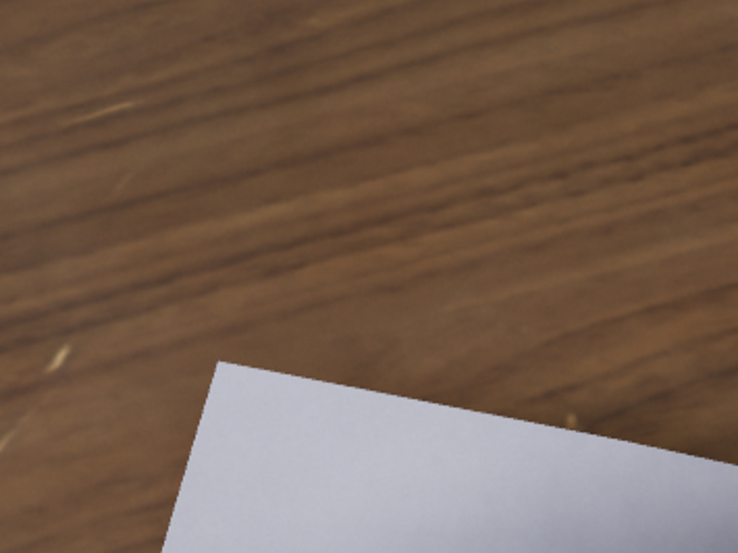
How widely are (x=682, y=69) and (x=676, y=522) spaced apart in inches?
3.81

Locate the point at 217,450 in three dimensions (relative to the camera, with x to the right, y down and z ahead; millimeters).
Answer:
(-27, 31, 238)

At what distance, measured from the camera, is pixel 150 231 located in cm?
25.8

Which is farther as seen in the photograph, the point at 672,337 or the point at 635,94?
the point at 635,94

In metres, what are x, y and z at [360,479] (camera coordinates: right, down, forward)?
(-0.001, 0.036, 0.235)

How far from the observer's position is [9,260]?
256mm

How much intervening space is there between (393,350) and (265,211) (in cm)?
3.8

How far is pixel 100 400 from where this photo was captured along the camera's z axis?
24.4 cm

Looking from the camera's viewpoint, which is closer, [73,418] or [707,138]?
[73,418]

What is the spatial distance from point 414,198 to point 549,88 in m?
0.04

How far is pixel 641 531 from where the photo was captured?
230 millimetres

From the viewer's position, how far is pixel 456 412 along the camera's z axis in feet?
0.79

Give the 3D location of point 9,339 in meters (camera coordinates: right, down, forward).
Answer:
(-0.065, 0.012, 0.249)

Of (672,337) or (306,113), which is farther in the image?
(306,113)

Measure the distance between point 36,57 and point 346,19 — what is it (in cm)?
6.2

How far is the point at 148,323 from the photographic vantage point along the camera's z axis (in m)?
0.25

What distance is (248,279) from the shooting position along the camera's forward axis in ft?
0.83

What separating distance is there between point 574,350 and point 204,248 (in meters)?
0.07

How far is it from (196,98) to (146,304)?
4.5cm

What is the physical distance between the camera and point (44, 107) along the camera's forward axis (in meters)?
0.27

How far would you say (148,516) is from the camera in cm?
23.5
